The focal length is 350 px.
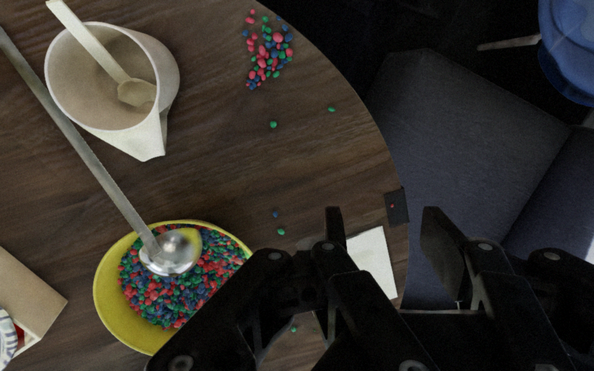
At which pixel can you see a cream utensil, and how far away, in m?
(132, 95), 0.344 m

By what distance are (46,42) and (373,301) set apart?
39.2cm

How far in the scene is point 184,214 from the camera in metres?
0.410

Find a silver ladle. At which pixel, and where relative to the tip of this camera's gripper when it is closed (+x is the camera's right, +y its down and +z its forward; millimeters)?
[171,255], offset (-161, 50, 169)

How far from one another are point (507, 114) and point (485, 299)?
52.77 inches

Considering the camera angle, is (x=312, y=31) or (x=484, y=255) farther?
(x=312, y=31)

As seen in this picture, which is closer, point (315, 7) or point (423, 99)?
point (423, 99)

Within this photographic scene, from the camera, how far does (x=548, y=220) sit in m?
1.218

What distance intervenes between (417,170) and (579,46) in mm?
701

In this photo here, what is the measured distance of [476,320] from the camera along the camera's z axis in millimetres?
90

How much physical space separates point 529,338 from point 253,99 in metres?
0.342

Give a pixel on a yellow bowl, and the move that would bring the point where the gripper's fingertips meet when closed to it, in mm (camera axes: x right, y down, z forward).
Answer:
[104, 281], offset (-241, 83, 195)

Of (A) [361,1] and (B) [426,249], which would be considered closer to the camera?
(B) [426,249]

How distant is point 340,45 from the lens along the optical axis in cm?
136.8

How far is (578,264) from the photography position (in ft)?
0.352

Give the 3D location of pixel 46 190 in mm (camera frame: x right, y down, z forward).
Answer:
(-272, 5, 377)

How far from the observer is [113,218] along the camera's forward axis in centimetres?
39.9

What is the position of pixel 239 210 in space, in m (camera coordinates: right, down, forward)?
(-0.069, 0.030, 0.418)

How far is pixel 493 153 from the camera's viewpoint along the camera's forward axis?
1243mm

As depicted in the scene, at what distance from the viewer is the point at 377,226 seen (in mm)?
454
